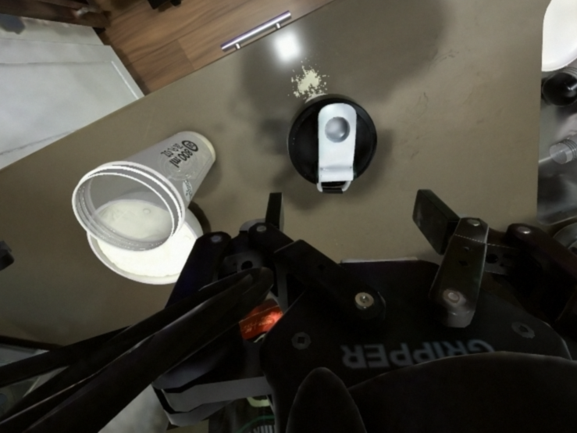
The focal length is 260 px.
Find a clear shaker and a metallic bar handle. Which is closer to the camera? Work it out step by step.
Clear shaker: at (135, 206), depth ≈ 31.5 cm
Metallic bar handle: at (258, 29), depth ≈ 43.2 cm
Depths: 31.5 < 43.2
Answer: clear shaker
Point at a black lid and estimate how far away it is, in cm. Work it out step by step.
Pixel: (316, 146)
Edges: (298, 173), (364, 107)
Size in the image = sqrt((364 - 298)^2 + (173 - 107)^2) = 93 px
Real size ≈ 9.2 cm
Depth = focal length * real size / size in the image = 260 * 9.2 / 93 = 25.7 cm
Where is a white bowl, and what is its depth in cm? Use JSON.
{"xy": [101, 255], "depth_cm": 41.9}
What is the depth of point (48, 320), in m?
0.58
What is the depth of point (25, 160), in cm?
40.4
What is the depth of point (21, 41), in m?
0.67
